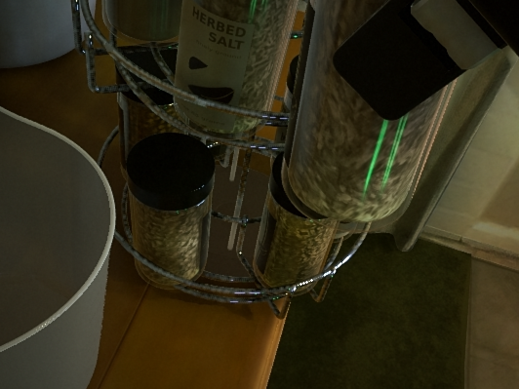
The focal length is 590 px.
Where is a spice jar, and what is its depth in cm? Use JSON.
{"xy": [154, 238], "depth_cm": 30.8}
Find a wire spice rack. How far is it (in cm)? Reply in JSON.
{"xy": [248, 195], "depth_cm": 42.0}
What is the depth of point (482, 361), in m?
1.40
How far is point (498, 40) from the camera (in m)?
0.10
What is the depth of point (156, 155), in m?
0.30
